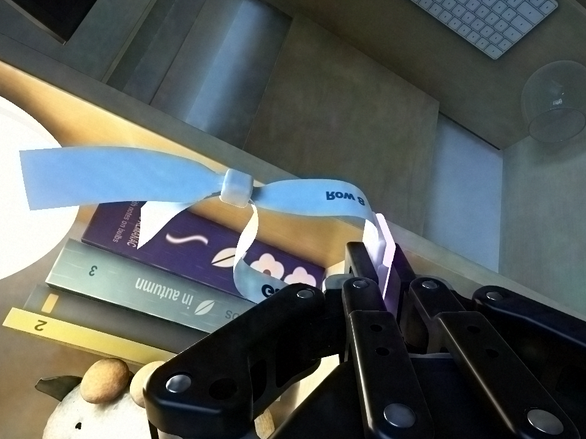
Query: how much further forward from the gripper tips to the grey book located at (104, 320)
Result: 8.2 centimeters.
Query: What horizontal-and-vertical displacement aligns the gripper with the yellow book located at (23, 318)?
Result: Left by 22.2 centimeters and down by 7.8 centimeters.
Query: I'm the arm. In my wrist camera, how far is the grey book located at (104, 320) above or below where I'm pointing?
Result: Down by 9.1 centimeters.
